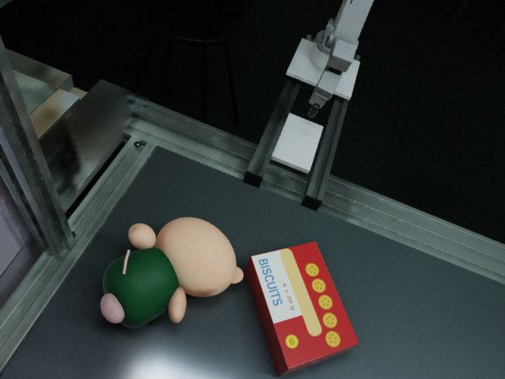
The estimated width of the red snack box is 11 cm.
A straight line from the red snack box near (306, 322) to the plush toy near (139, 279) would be 21 cm long.
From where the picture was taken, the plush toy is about 44 cm away.
